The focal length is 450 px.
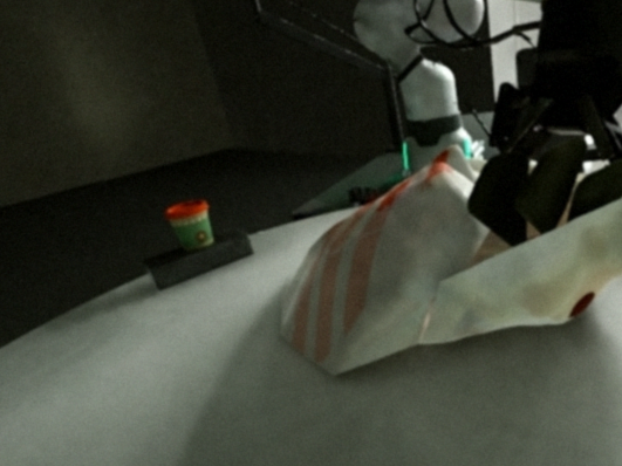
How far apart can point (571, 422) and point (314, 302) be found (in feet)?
0.746

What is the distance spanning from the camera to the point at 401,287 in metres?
0.317

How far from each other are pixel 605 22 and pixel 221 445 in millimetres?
404

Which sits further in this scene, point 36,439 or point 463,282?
point 36,439

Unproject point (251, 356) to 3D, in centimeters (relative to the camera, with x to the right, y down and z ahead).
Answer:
(-4.0, 11.2, 43.1)

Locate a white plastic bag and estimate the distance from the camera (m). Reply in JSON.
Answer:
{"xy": [355, 305], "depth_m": 0.355}

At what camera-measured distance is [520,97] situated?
0.357 meters

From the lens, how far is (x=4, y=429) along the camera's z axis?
439 millimetres

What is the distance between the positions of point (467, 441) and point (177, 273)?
0.451 meters

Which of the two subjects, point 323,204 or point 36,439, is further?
point 323,204

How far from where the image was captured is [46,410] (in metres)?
0.447

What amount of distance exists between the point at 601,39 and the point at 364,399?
0.316 meters

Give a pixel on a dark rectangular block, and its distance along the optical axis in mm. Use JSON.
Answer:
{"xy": [162, 269], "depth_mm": 624}

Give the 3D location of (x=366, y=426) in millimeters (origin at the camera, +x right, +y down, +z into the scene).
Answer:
(46, 133, 307)

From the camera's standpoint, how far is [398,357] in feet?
1.191

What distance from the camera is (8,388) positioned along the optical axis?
0.502 meters

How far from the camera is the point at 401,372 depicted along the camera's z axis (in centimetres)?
34.5

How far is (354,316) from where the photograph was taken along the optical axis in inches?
13.84
